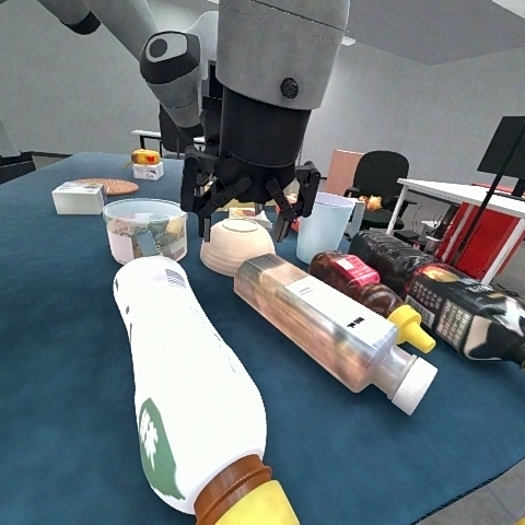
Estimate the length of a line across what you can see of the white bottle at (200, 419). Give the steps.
Physical span ≈ 18.4 cm
Edges: (174, 260), (217, 521)
Apparent span = √((217 - 174)² + (521 - 260)²) = 265 px
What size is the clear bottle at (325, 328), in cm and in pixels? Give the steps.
Physical span ≈ 17.9 cm
Edges: (235, 272), (404, 377)
Apparent span = √((404 - 235)² + (377 - 272)²) = 199 px
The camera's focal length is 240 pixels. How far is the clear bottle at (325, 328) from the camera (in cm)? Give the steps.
Distance from the camera = focal length × physical span / apparent span = 240 × 17.9 / 199 = 21.6 cm
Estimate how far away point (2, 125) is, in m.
0.689
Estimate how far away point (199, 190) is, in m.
0.383
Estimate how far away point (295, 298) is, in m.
0.225
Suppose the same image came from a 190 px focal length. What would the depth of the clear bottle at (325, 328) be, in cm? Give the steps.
Distance from the camera = focal length × physical span / apparent span = 190 × 17.9 / 199 = 17.1 cm
